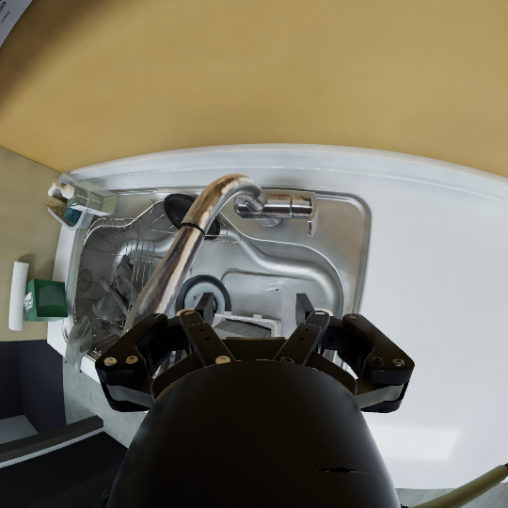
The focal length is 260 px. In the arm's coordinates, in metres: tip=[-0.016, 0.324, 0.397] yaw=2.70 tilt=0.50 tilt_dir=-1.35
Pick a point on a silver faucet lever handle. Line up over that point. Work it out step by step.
Silver faucet lever handle: at (304, 198)
Spot straight below the gripper: (313, 300)
Error right in the picture ≈ 0.019 m (measured in the arm's xy plane; from this camera angle, the point appears left of the landing spot)
Error up in the picture ≈ 0.153 m
Picture right, in the arm's axes = (cos(yaw), sin(yaw)) = (cos(2.70), sin(2.70)) = (-0.904, 0.427)
Picture up, in the arm's axes = (-sin(yaw), cos(yaw)) = (-0.427, -0.904)
Move = error right × picture right + error up × picture up = 0.019 × (-0.904, 0.427) + 0.153 × (-0.427, -0.904) = (-0.083, -0.130) m
New position = tip + move = (-0.016, 0.324) + (-0.083, -0.130) = (-0.099, 0.194) m
Distance to move = √((-0.083)² + (-0.130)²) = 0.154 m
Already lined up (within 0.02 m)? 0.154 ≥ 0.02, so no
